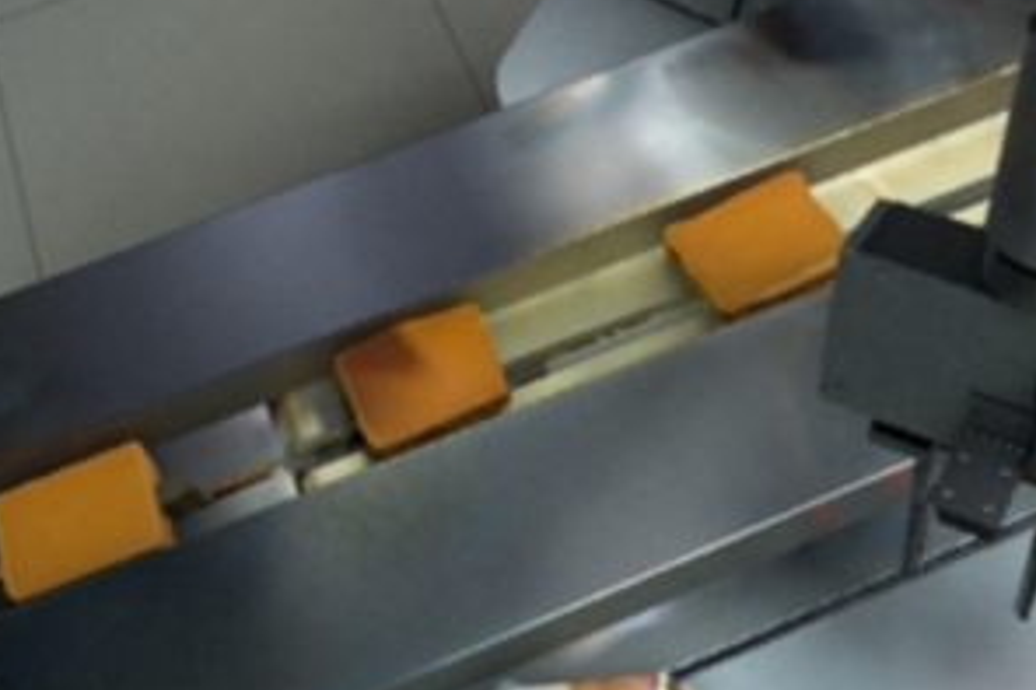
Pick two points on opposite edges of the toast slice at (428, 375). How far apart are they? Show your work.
Actual size ≈ 8.5 cm
Edges: (353, 409), (496, 346)
Size in pixels = √((496 − 353)² + (409 − 346)²) = 156 px
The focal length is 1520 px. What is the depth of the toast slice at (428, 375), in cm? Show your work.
Distance from the camera = focal length × actual size ÷ size in pixels = 1520 × 8.5 ÷ 156 = 82.8 cm
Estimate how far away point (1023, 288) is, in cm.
53.2
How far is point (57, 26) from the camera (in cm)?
218.2
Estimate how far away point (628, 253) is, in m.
0.91
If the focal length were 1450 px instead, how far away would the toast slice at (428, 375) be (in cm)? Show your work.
Distance from the camera = focal length × actual size ÷ size in pixels = 1450 × 8.5 ÷ 156 = 79.0 cm
